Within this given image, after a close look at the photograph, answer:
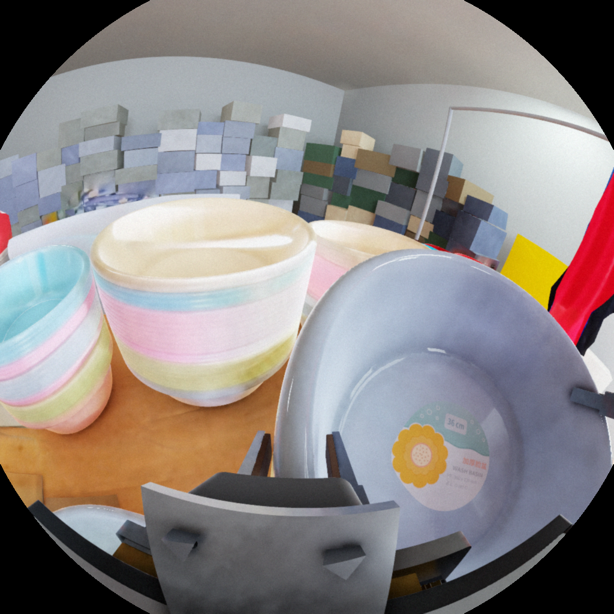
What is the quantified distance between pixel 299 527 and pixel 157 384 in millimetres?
409

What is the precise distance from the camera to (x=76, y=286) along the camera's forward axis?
0.829ft

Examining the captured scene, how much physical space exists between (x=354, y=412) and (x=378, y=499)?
0.09 meters

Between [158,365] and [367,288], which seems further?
[158,365]

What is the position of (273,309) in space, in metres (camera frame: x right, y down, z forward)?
(-0.045, 0.003, 0.322)

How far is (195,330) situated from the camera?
26.7cm

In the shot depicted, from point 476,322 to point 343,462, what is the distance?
0.27 m

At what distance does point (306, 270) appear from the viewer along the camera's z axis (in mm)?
358

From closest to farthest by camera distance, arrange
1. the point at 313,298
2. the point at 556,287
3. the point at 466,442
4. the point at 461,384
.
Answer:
1. the point at 466,442
2. the point at 461,384
3. the point at 313,298
4. the point at 556,287

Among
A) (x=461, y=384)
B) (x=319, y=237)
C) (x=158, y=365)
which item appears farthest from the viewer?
(x=319, y=237)

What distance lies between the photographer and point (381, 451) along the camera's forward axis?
0.632 feet

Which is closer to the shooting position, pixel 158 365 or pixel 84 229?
pixel 158 365

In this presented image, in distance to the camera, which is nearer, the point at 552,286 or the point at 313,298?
the point at 313,298

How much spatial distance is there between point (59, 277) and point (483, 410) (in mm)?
835

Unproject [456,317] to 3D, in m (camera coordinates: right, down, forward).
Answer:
(0.187, 0.013, 0.256)

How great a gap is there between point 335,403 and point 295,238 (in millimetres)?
356

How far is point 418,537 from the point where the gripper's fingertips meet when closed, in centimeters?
17.8

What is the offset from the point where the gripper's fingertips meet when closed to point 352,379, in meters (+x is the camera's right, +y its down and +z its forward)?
(0.051, 0.001, 0.120)

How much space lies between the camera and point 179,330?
0.26 m

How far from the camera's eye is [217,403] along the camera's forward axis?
43.2cm

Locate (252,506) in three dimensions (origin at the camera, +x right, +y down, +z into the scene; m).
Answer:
(-0.005, 0.020, 0.017)

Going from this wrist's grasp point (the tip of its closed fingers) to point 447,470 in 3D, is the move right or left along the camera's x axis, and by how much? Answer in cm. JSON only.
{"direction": "right", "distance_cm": 15.1}

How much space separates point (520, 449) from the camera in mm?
179

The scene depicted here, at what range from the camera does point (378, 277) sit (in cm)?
18.3

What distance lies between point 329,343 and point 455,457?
214 mm

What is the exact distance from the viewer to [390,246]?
0.73m

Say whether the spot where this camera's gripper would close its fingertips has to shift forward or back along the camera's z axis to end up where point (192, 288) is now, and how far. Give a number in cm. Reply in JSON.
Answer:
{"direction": "forward", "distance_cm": 12.5}
